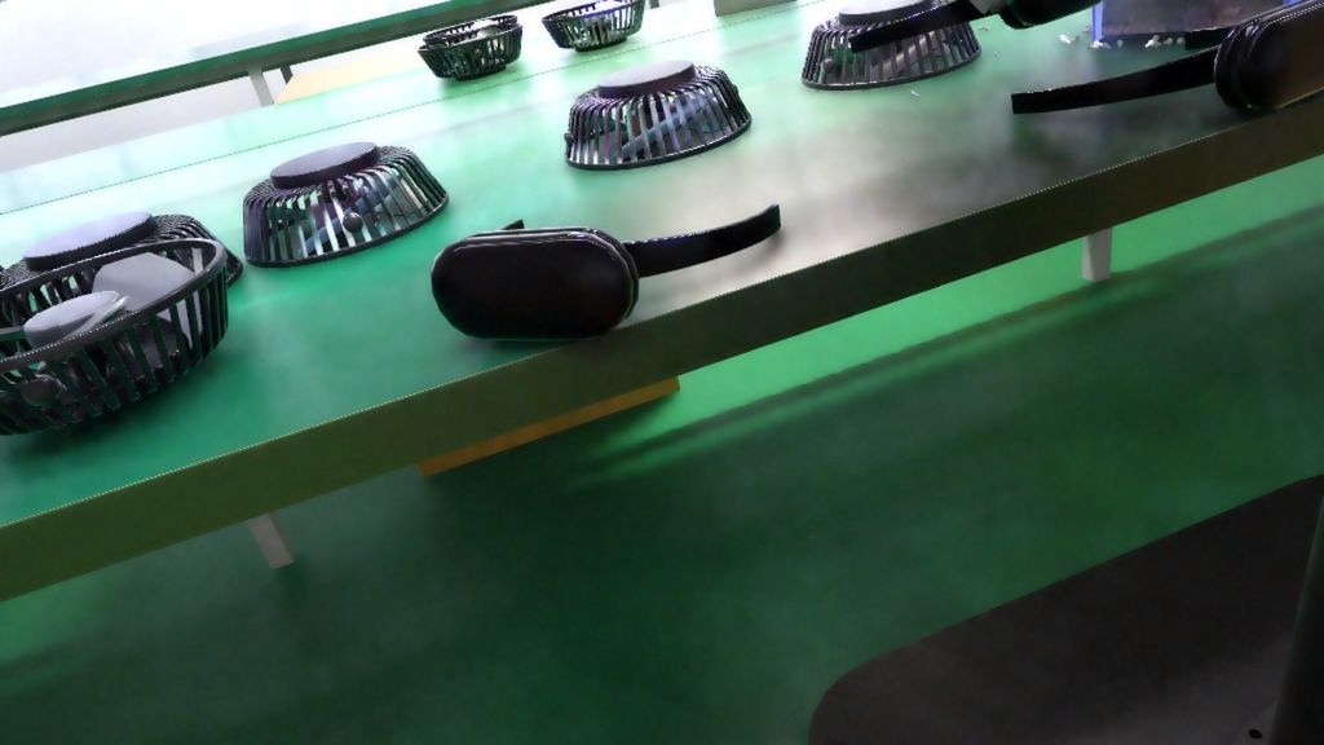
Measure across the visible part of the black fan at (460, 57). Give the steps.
Actual size ≈ 12.6 cm
Edge pixels: (428, 66), (520, 43)
Size in the image = √((520 - 428)² + (66 - 43)²) = 95 px
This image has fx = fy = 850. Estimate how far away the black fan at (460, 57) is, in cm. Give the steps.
Depth = focal length · actual size / size in the image = 850 · 12.6 / 95 = 112.7 cm
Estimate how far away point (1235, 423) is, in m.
1.368
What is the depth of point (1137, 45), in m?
0.617
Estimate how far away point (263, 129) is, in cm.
112.6
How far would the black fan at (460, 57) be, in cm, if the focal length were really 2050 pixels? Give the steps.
Depth = focal length · actual size / size in the image = 2050 · 12.6 / 95 = 271.9 cm
